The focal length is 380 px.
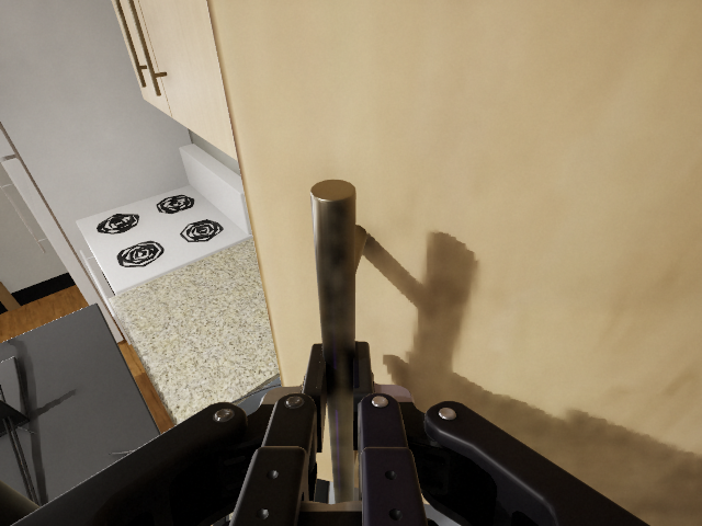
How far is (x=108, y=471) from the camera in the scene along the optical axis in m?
0.08

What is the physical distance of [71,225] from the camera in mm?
1696

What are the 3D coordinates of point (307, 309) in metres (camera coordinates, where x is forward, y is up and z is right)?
(0.172, -0.021, -0.020)

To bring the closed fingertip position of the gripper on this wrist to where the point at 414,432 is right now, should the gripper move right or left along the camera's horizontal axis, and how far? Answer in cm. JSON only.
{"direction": "right", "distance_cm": 2.2}

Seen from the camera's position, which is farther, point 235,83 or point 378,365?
point 378,365

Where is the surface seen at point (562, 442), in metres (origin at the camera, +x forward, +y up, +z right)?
(0.195, -0.093, 0.109)

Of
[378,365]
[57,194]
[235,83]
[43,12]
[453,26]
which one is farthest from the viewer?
[57,194]

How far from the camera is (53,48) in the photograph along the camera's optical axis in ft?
4.53

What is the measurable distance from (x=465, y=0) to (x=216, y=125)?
759 millimetres

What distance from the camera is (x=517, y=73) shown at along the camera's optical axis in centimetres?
9.8

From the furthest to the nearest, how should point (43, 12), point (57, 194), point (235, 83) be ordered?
point (57, 194) > point (43, 12) > point (235, 83)

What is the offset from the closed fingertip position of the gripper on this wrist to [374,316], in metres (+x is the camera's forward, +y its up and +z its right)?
(0.011, 0.018, 0.015)

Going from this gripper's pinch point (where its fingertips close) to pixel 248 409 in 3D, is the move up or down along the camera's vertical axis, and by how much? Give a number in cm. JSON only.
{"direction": "down", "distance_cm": 36.6}

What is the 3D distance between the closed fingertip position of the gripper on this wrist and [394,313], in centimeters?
3.1

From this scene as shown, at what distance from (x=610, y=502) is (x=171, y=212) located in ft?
6.14

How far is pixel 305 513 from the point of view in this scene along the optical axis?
0.08 metres

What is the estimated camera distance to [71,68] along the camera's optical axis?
1.44 meters

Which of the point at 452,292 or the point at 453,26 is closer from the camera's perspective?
the point at 453,26

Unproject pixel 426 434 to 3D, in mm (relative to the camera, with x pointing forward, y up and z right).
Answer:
(102, -47, 20)

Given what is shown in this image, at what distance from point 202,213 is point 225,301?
2.049 ft

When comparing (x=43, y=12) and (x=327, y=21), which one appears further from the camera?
(x=43, y=12)

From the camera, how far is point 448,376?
0.18m

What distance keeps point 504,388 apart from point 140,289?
1399 millimetres

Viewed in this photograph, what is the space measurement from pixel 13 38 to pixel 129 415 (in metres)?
1.38

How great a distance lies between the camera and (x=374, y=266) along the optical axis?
0.15 metres

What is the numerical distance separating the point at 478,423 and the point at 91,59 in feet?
6.28

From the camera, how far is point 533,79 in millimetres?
98
